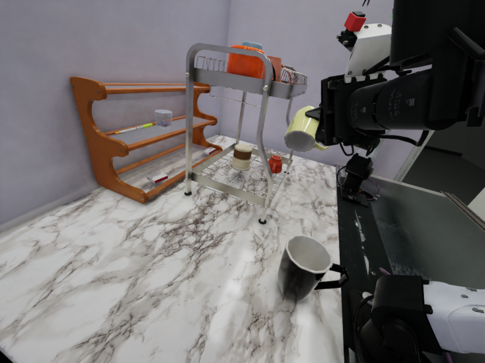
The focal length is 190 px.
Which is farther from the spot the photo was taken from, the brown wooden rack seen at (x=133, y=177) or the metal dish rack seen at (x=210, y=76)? the brown wooden rack
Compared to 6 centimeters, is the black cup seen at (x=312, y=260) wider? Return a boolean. true
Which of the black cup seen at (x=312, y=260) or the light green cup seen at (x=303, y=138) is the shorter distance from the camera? the black cup
